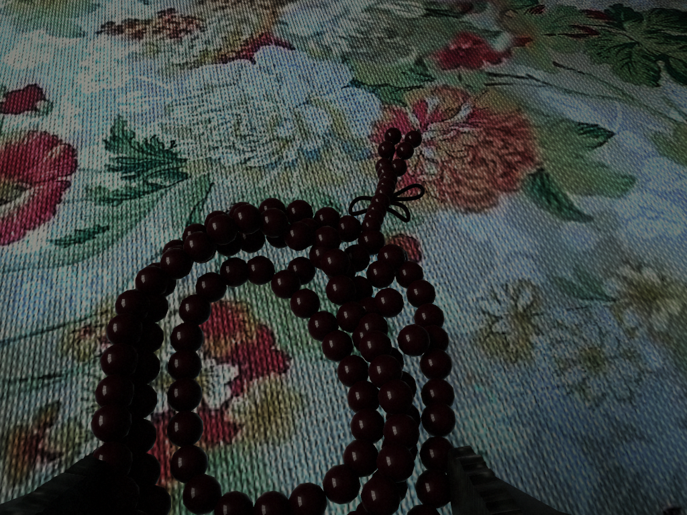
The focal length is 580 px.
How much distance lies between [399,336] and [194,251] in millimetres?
40

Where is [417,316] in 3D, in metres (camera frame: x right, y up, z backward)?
(0.014, -0.011, -0.109)

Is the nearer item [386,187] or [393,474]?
[393,474]

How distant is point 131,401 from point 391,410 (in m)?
0.040

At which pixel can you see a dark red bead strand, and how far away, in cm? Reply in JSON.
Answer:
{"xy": [402, 433], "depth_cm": 8.9}

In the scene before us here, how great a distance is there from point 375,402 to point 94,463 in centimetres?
4.3

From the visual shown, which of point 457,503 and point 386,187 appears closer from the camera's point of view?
point 457,503

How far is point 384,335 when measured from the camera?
100 millimetres

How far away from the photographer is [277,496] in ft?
0.280

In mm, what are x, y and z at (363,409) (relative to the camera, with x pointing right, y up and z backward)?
(3, -25, -96)

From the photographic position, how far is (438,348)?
0.104 m

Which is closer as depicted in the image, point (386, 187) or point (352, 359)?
point (352, 359)

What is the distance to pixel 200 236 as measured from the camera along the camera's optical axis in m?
0.106

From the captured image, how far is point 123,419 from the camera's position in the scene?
86 millimetres

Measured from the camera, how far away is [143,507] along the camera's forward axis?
0.273ft

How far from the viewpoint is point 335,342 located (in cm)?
10.3

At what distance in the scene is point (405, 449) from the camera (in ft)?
0.287
